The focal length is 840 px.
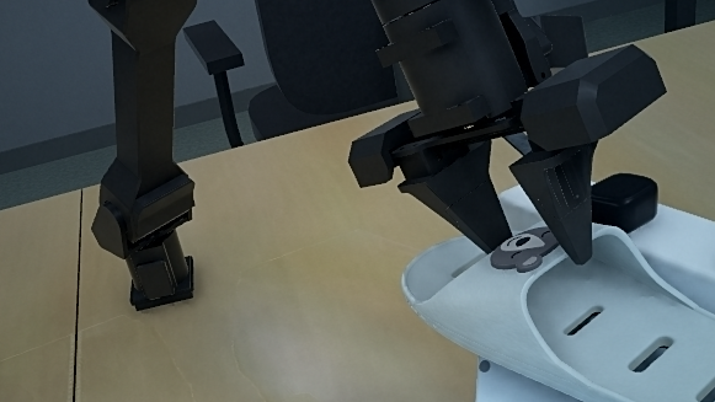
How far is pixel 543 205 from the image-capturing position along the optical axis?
41.9cm

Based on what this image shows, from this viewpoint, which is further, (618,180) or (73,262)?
(73,262)

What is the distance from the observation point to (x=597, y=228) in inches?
17.99

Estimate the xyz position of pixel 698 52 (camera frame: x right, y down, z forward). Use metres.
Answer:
(0.480, -0.210, 1.181)

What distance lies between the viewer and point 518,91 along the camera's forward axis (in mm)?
429

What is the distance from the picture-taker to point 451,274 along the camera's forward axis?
0.514 meters

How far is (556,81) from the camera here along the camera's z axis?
384 mm

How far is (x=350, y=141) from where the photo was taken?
3.655 ft

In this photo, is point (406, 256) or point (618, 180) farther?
point (406, 256)

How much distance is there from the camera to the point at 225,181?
1074 mm

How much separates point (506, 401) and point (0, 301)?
2.152ft

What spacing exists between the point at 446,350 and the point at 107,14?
38.9 cm

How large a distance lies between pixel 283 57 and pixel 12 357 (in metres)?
0.803

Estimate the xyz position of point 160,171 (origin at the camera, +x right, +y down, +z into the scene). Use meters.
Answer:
(-0.180, -0.027, 0.766)

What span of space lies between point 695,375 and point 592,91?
0.152 metres

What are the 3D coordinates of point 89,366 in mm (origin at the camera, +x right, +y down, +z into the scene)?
(-252, 156, 788)

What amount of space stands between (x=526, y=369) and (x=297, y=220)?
54.8cm

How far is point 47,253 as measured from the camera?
0.987 metres

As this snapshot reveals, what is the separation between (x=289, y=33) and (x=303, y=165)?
1.502ft

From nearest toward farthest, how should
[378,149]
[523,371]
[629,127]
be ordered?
[523,371]
[378,149]
[629,127]

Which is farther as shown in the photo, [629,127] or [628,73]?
[629,127]

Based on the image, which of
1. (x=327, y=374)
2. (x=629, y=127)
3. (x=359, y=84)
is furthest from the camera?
(x=359, y=84)

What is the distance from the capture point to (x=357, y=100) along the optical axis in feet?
5.220
